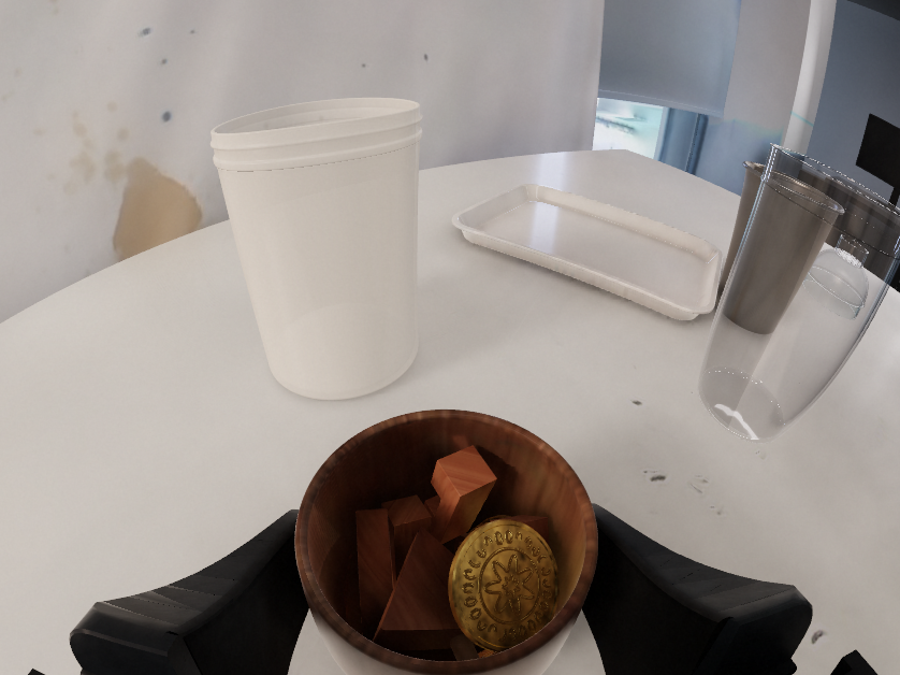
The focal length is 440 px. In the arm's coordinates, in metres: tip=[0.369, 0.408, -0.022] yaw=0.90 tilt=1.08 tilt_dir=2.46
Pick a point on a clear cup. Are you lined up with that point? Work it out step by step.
Clear cup: at (809, 260)
Where the gripper would land if lowered vertically: (442, 567)
Offset right in the picture ≈ 0.160 m
Offset up in the picture ≈ 0.077 m
Picture right, in the arm's axes = (cos(yaw), sin(yaw)) = (cos(0.90), sin(0.90)) = (0.622, 0.783)
Picture up, in the arm's axes = (-sin(yaw), cos(yaw)) = (-0.783, 0.622)
Move = offset right · picture right + offset up · picture up = 0.160 · (0.622, 0.783) + 0.077 · (-0.783, 0.622) = (0.039, 0.173) m
Target = tip + move = (0.369, 0.408) + (0.039, 0.173) = (0.408, 0.581) m
Distance to move = √(0.039² + 0.173²) = 0.177 m
Lined up (within 0.02 m)? 0.177 ≥ 0.02, so no
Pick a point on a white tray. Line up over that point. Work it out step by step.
White tray: at (629, 242)
Where the gripper would land if lowered vertically: (442, 567)
Offset right in the picture ≈ 0.198 m
Offset up in the picture ≈ 0.325 m
Picture right, in the arm's axes = (cos(yaw), sin(yaw)) = (cos(0.90), sin(0.90)) = (0.622, 0.783)
Picture up, in the arm's axes = (-sin(yaw), cos(yaw)) = (-0.783, 0.622)
Move = offset right · picture right + offset up · picture up = 0.198 · (0.622, 0.783) + 0.325 · (-0.783, 0.622) = (-0.131, 0.357) m
Target = tip + move = (0.369, 0.408) + (-0.131, 0.357) = (0.238, 0.765) m
Distance to move = √((-0.131)² + 0.357²) = 0.380 m
Lined up already (within 0.02 m)? 0.380 ≥ 0.02, so no
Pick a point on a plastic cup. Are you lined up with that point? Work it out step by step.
Plastic cup: at (315, 255)
Where the gripper would land if lowered vertically: (442, 567)
Offset right in the picture ≈ -0.050 m
Offset up in the picture ≈ 0.105 m
Picture right, in the arm's axes = (cos(yaw), sin(yaw)) = (cos(0.90), sin(0.90)) = (0.622, 0.783)
Picture up, in the arm's axes = (-sin(yaw), cos(yaw)) = (-0.783, 0.622)
Move = offset right · picture right + offset up · picture up = -0.050 · (0.622, 0.783) + 0.105 · (-0.783, 0.622) = (-0.113, 0.026) m
Target = tip + move = (0.369, 0.408) + (-0.113, 0.026) = (0.256, 0.434) m
Distance to move = √((-0.113)² + 0.026²) = 0.116 m
Lined up (within 0.02 m)? 0.116 ≥ 0.02, so no
